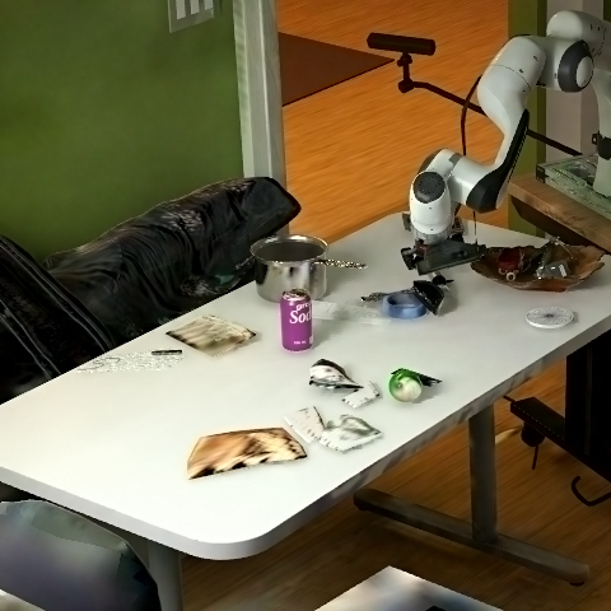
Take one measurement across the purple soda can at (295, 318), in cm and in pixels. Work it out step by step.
Actual size ≈ 13.3 cm
Edge pixels: (294, 287), (298, 351)
Size in the image = √((298 - 294)² + (351 - 287)²) = 64 px
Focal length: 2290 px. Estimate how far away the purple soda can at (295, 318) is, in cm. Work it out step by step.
Depth = focal length × actual size / size in the image = 2290 × 13.3 / 64 = 475.9 cm
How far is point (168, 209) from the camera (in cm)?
556.3
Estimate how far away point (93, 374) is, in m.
4.69
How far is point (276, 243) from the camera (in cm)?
509.5
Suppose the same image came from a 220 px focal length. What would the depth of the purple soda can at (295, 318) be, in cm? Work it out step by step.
Depth = focal length × actual size / size in the image = 220 × 13.3 / 64 = 45.7 cm
